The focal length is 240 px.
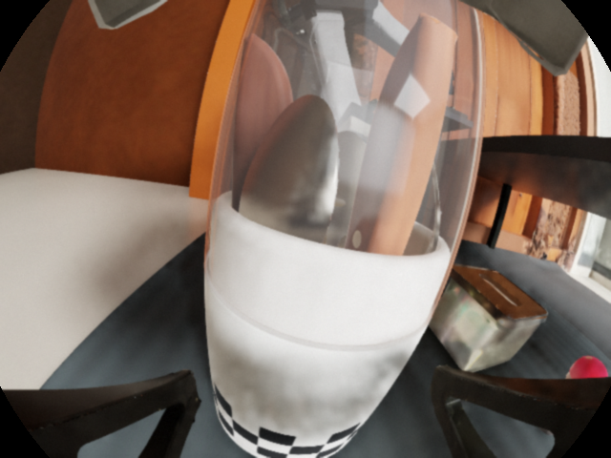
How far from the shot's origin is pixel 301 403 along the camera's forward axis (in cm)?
6.8

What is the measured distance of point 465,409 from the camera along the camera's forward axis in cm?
13.8

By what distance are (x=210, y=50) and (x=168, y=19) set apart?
14.48 inches

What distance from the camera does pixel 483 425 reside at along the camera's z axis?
0.116 meters

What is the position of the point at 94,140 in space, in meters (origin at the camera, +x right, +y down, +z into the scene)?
(-1.141, -0.479, 0.858)

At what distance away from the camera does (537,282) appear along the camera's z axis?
1.580ft

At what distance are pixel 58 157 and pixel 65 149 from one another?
110 mm

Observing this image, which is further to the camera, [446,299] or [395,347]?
[446,299]

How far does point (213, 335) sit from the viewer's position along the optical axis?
0.083 m

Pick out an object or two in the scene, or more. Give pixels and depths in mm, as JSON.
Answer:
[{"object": "tissue box lid", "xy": [501, 308], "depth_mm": 165}, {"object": "white cutlery container", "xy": [282, 416], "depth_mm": 73}]

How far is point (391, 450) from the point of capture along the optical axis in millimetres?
110

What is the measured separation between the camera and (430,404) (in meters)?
0.151

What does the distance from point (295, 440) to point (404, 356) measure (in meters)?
0.066

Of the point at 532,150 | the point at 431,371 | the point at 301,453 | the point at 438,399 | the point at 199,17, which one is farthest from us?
the point at 199,17

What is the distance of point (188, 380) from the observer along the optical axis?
0.213ft

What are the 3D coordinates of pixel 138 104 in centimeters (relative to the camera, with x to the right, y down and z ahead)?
(-78.8, -58.9, 81.6)

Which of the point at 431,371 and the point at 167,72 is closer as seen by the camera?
the point at 431,371

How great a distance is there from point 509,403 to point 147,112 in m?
1.258
